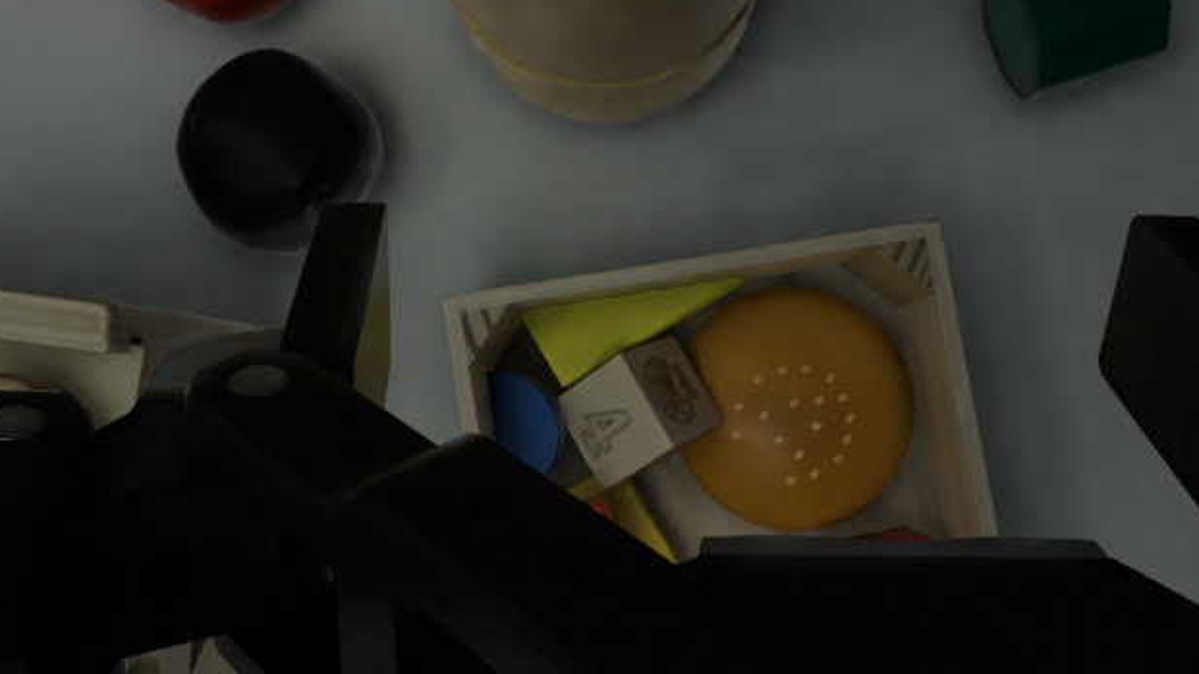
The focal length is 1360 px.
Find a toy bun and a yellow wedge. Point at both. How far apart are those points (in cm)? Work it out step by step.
Toy bun: pixel (790, 445), depth ~ 38.7 cm
Yellow wedge: pixel (572, 350), depth ~ 38.2 cm
Offset across the image ~ 6.8 cm
Depth offset = 38.7 - 38.2 = 0.5 cm
Distance = sqrt(offset across the image**2 + depth offset**2) = sqrt(6.8**2 + 0.5**2) = 6.8 cm
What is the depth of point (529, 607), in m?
0.082
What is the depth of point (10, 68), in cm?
43.0
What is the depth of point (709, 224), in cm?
41.7
